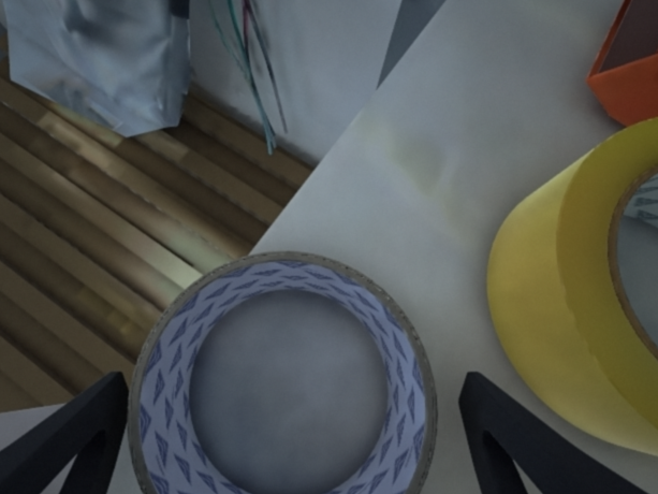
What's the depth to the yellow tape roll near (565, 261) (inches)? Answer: It's 4.6 inches away.
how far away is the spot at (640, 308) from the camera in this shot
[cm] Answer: Depth: 16.1 centimetres.
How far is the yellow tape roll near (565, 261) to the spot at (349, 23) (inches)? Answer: That's roughly 14.7 inches.
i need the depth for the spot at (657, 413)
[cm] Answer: It's about 10.5 centimetres away.
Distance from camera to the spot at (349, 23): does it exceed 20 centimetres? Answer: yes
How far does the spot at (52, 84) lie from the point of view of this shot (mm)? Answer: That's 676 millimetres.
